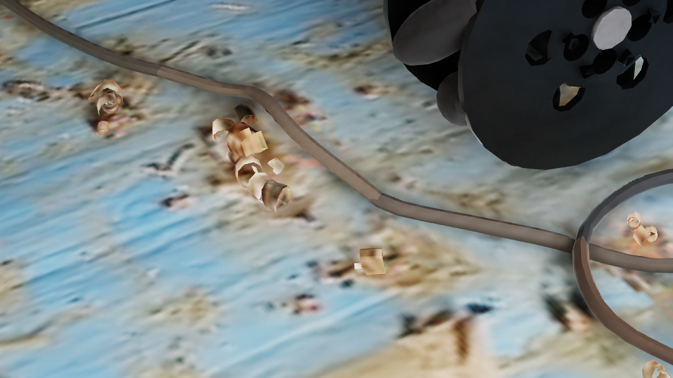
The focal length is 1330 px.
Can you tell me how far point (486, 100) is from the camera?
538 mm

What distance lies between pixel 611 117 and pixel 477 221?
7.6 centimetres

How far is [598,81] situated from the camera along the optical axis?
22.22 inches

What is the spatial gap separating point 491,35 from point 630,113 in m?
0.103

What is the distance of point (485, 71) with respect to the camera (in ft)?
1.732

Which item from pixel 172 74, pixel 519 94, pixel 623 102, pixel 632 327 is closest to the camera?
pixel 632 327

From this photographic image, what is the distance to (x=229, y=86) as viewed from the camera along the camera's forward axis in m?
0.641

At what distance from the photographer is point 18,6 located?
70.3 centimetres

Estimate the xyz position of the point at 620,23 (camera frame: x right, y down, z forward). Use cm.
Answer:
(11.7, -6.8, 54.6)

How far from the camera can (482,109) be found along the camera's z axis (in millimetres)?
540

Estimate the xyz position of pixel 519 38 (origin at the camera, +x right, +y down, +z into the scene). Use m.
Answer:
(0.073, -0.060, 0.526)

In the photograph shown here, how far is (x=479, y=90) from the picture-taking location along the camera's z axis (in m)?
0.532

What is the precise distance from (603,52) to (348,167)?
12.2cm

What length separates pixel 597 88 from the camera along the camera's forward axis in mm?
567

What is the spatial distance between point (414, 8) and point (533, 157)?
8.3 centimetres

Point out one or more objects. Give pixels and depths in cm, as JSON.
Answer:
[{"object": "long cable", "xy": [568, 243], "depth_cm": 56.2}]

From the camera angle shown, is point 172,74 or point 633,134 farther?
point 172,74

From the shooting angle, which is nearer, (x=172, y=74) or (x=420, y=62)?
(x=420, y=62)
